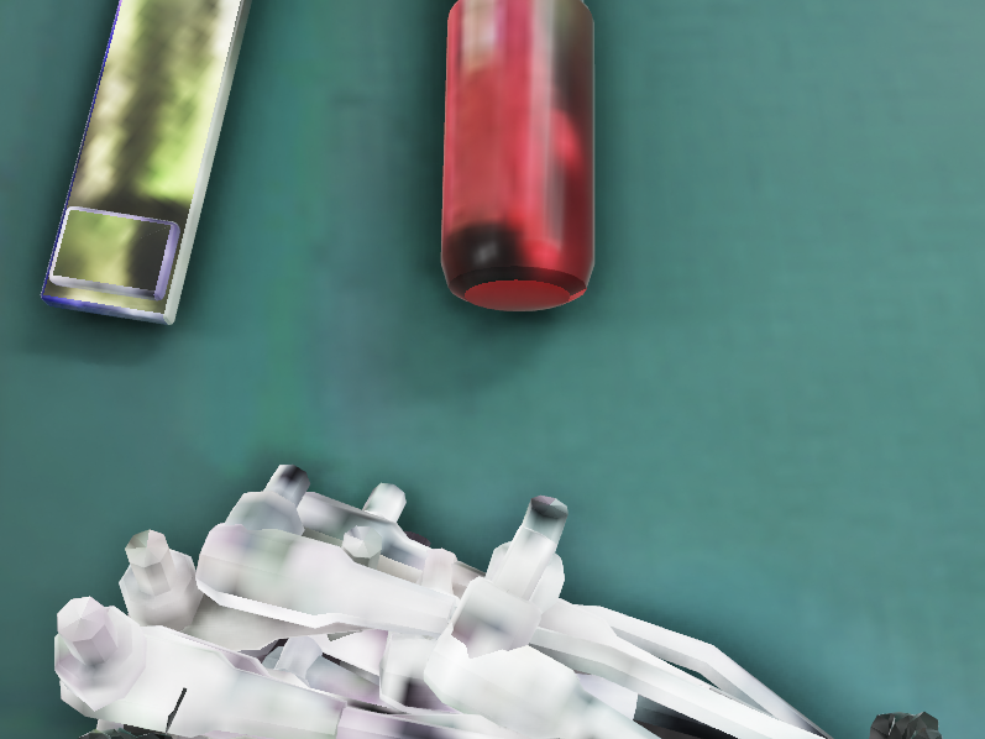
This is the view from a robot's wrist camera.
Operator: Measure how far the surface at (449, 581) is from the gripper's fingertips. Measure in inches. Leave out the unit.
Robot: 3.6
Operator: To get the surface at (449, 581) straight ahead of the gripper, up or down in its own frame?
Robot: down
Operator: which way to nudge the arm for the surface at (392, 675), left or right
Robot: left
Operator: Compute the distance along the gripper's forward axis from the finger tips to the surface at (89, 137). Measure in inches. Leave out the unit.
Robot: 5.0
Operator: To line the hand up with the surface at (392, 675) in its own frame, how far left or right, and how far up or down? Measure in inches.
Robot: left: 0.7 and down: 1.8
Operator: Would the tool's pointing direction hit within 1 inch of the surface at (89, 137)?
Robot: no
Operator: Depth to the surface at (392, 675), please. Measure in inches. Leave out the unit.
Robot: 6.9
